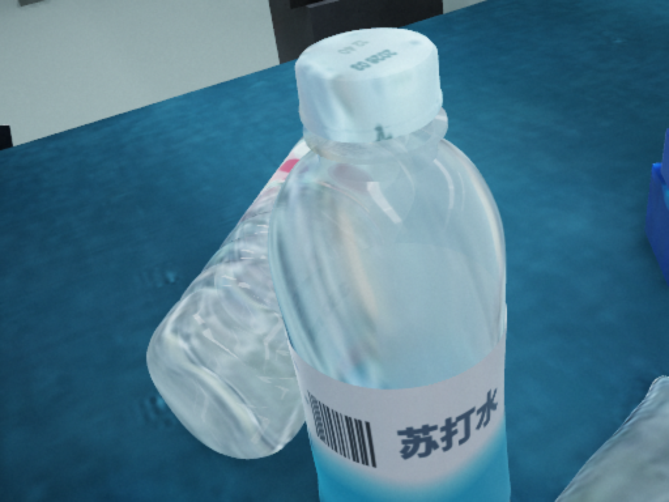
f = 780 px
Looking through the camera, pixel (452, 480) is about 199 millimeters away.
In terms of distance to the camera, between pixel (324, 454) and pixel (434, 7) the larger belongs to pixel (434, 7).
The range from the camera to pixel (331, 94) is 152 millimeters.
